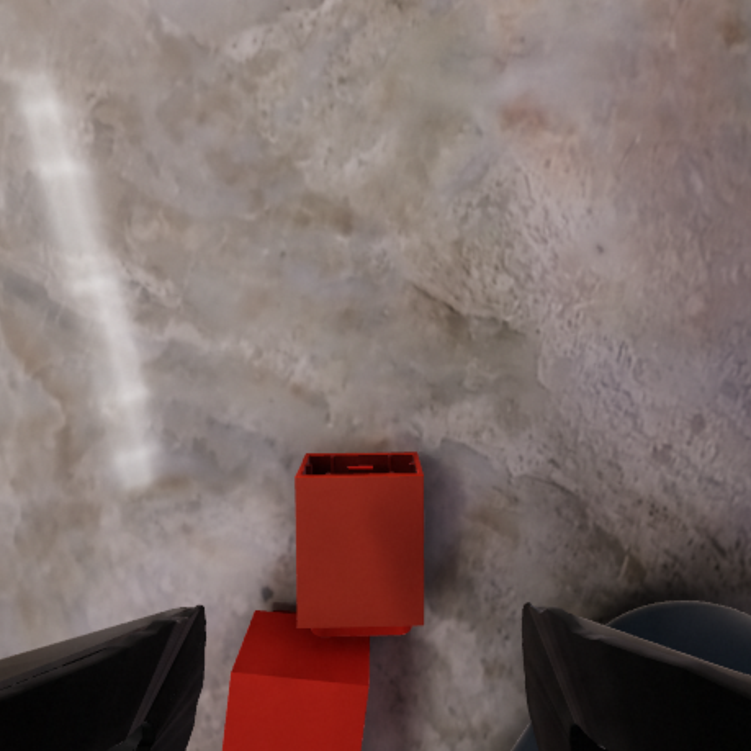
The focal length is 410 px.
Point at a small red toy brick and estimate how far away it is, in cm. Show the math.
Pixel: (382, 539)
Endpoints: (296, 544), (423, 544)
Span in the image = 423 − 296 = 127 px
Real span ≈ 3.1 cm
Distance = focal length × real span ÷ span in the image = 410 × 3.1 ÷ 127 = 10.0 cm
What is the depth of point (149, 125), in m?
0.113
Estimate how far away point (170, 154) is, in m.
0.114
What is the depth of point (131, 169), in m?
0.114
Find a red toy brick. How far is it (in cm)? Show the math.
Pixel: (316, 694)
Endpoints: (225, 721), (362, 737)
Span in the image = √((362 − 225)² + (737 − 721)²) = 138 px
Real span ≈ 3.2 cm
Distance = focal length × real span ÷ span in the image = 410 × 3.2 ÷ 138 = 9.5 cm
